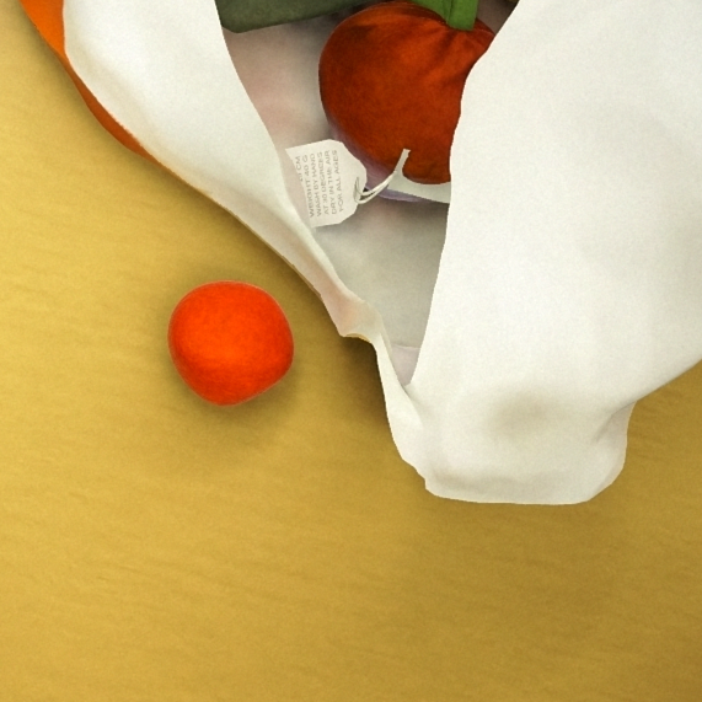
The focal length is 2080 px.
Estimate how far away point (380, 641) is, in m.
0.75
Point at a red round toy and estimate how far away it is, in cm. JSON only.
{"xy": [228, 359], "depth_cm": 73.6}
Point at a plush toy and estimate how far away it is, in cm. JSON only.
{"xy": [371, 70], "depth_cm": 75.3}
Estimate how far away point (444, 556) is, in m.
0.77
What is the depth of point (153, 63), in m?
0.77
